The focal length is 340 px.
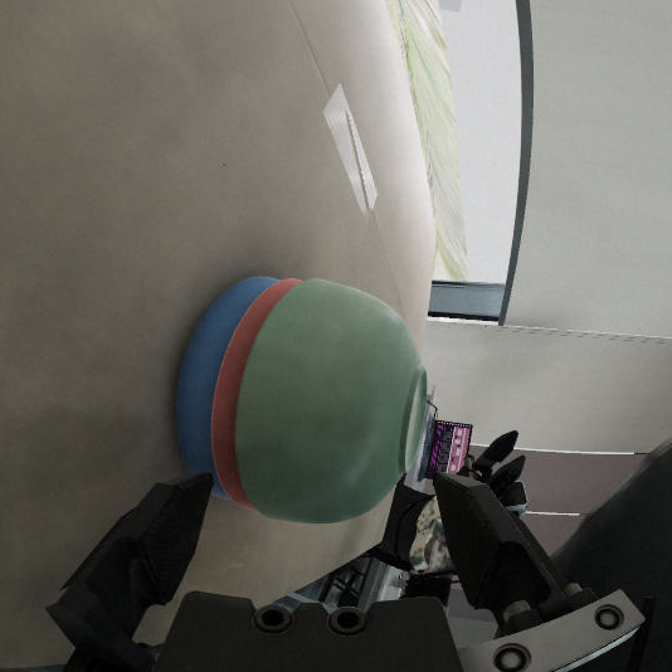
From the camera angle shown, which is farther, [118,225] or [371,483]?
[371,483]

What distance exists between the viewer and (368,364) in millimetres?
130

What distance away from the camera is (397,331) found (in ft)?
0.495

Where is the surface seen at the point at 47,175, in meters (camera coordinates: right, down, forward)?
(-0.089, -0.048, 0.071)

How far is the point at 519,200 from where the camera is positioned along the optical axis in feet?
2.994

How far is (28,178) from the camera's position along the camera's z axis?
0.065 meters

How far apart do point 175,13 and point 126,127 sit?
0.067 metres

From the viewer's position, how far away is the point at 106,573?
5.2cm

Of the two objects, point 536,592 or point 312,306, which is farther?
point 312,306

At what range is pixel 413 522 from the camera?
108.7cm

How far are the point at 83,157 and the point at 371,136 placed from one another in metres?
0.340

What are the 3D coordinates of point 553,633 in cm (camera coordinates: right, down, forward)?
(3.5, 4.8, 3.3)

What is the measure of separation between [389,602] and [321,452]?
0.275 feet

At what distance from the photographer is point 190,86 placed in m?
0.115

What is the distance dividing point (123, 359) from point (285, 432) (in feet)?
0.216

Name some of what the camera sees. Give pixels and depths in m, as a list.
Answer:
- green bowl [320, 386]: 0.123 m

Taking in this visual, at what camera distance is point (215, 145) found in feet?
0.455

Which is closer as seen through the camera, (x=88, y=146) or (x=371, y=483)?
(x=88, y=146)
